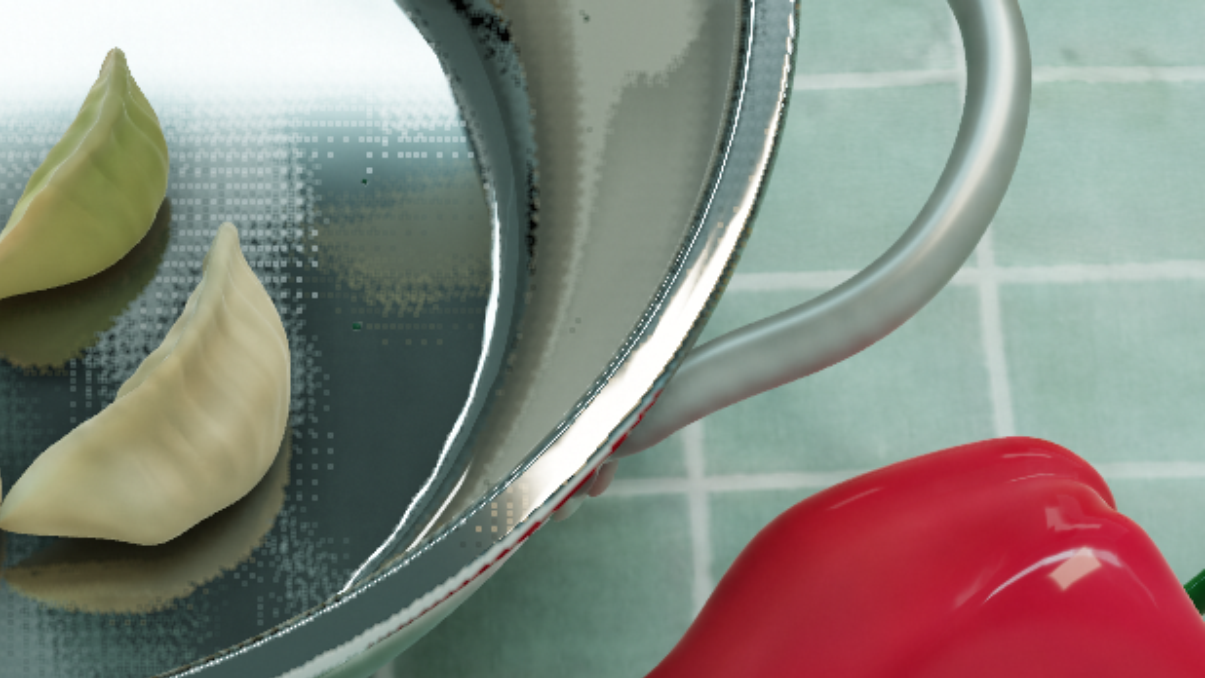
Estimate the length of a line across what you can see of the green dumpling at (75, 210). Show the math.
True span ≈ 1.9 cm
Edge pixels: (29, 180), (132, 247)
Apparent span = √((132 − 29)² + (247 − 180)²) = 123 px
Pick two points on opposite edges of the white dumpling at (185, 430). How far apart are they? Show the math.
True span ≈ 2.6 cm
Edge pixels: (125, 382), (255, 486)
Apparent span = √((255 − 125)² + (486 − 382)²) = 166 px
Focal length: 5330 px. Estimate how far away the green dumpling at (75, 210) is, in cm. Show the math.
Distance = focal length × true span / apparent span = 5330 × 1.9 / 123 = 82.3 cm
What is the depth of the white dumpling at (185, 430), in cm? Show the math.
Distance = focal length × true span / apparent span = 5330 × 2.6 / 166 = 83.5 cm
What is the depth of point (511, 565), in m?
0.784
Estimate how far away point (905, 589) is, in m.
0.704
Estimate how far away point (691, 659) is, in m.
0.723
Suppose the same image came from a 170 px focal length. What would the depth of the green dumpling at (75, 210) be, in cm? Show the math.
Distance = focal length × true span / apparent span = 170 × 1.9 / 123 = 2.6 cm
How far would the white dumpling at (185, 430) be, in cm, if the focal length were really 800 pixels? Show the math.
Distance = focal length × true span / apparent span = 800 × 2.6 / 166 = 12.5 cm
